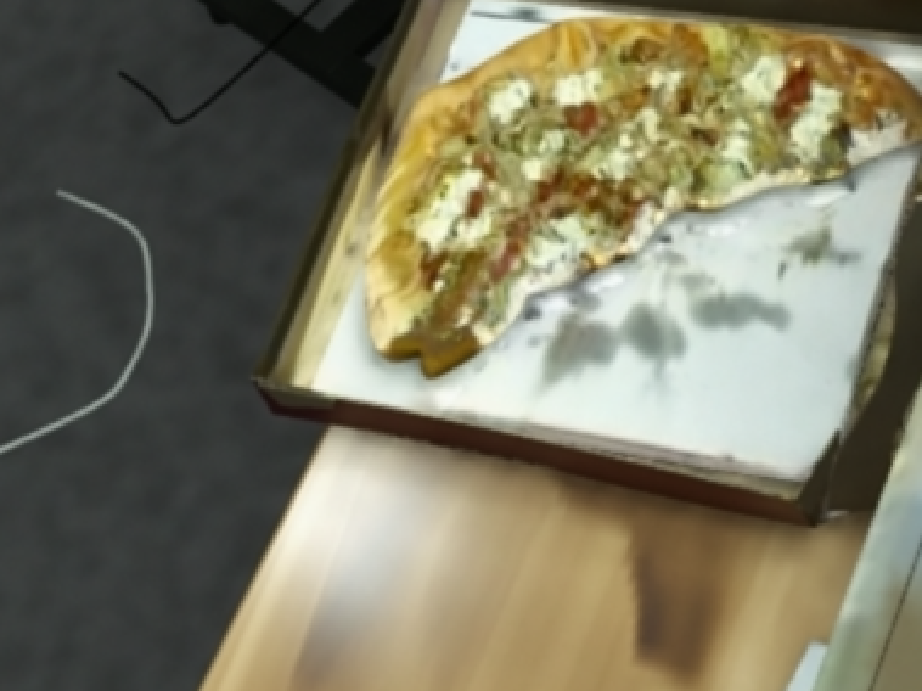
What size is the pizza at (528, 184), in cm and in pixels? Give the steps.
Real span: about 41.7 cm
Edges: (365, 263), (831, 38)
Span in the image = sqrt((831 - 365)^2 + (263 - 38)^2) = 517 px
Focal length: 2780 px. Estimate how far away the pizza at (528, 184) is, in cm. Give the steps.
Distance from the camera = focal length * real span / span in the image = 2780 * 41.7 / 517 = 224.2 cm
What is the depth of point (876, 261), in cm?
214.4
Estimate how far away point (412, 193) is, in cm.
228.1
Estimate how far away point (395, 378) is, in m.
2.21
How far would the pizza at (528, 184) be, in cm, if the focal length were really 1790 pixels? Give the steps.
Distance from the camera = focal length * real span / span in the image = 1790 * 41.7 / 517 = 144.4 cm
